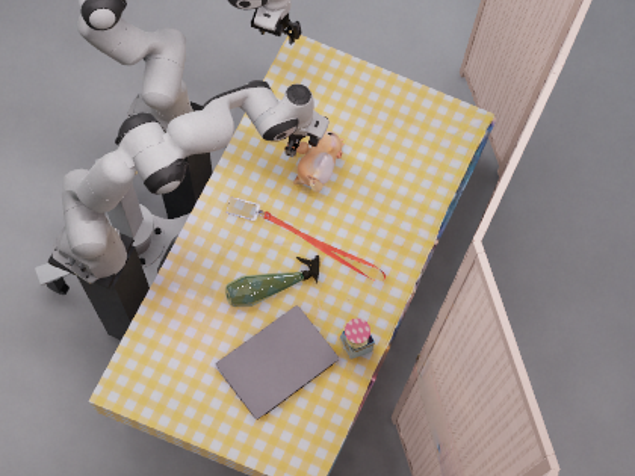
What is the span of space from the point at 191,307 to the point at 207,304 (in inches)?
1.99

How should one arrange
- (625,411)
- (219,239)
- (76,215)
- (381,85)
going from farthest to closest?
(625,411) → (381,85) → (219,239) → (76,215)

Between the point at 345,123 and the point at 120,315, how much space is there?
97.9 cm

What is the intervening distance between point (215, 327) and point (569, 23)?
4.523ft

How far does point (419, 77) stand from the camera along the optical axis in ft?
14.185

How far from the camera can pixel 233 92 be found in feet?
9.416

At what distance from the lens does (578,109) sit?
4.293 metres

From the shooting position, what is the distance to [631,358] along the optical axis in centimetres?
391.6

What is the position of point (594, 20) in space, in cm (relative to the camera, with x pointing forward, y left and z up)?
(445.3, -117.1, 91.9)

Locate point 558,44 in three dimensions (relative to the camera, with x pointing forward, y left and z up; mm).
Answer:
(3224, -736, 591)

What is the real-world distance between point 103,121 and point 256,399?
1.615 meters

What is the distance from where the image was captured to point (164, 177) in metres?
2.651

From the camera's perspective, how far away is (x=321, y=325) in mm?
3174

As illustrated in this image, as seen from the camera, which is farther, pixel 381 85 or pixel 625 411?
pixel 625 411

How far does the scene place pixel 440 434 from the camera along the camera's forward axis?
9.988 ft

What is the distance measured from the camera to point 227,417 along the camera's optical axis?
3064 mm

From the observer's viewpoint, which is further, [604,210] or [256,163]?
[604,210]
